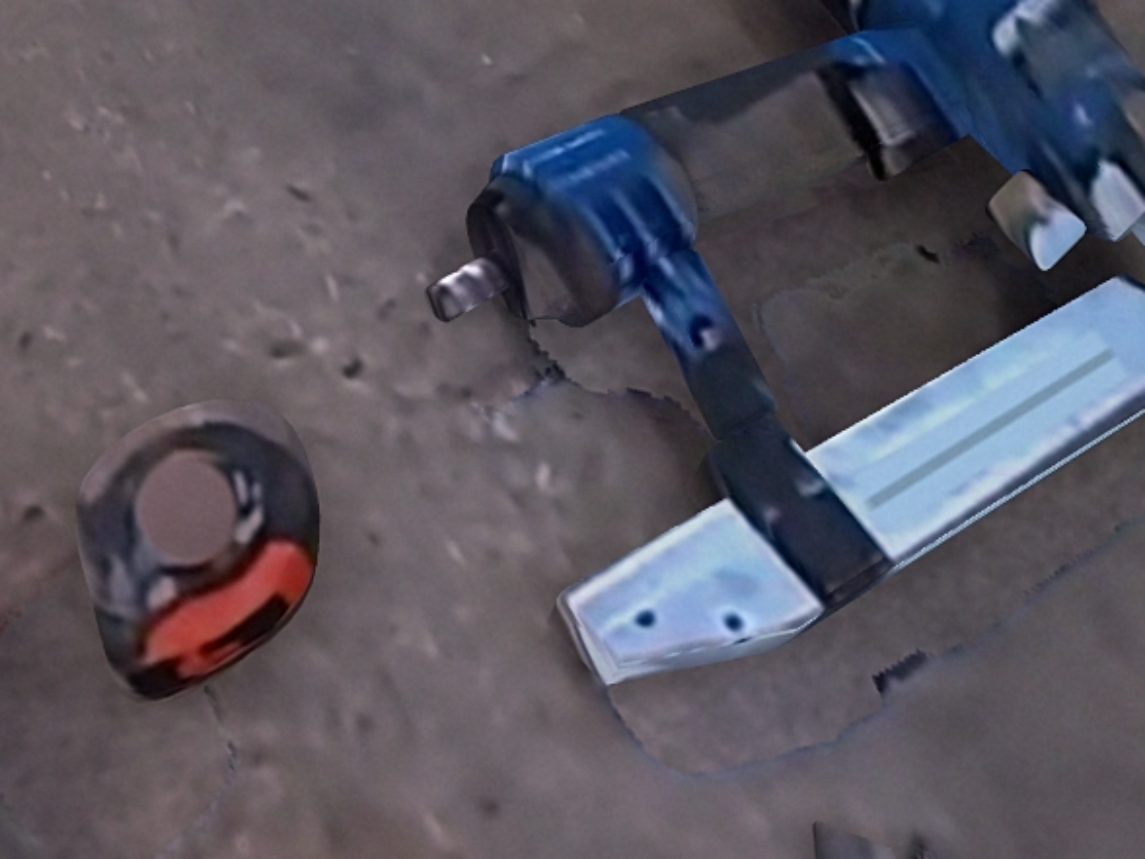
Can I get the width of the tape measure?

0.072 m

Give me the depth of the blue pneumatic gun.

0.622 m

